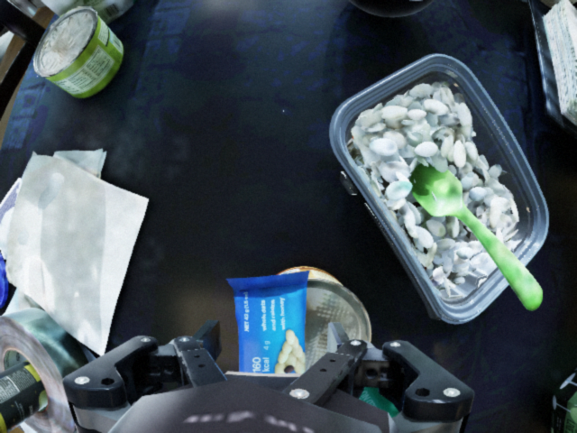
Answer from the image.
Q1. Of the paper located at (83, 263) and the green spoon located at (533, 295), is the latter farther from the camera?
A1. no

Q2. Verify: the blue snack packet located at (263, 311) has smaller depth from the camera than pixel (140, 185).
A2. yes

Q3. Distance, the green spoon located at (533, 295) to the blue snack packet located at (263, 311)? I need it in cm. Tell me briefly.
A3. Estimated: 20.5cm.

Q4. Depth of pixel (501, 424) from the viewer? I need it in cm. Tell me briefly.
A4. Approximately 23.7cm.

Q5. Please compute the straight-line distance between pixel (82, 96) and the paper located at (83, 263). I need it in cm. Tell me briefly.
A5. 17.8cm or so.

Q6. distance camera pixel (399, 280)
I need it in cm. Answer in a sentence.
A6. I'd estimate 24.4cm.

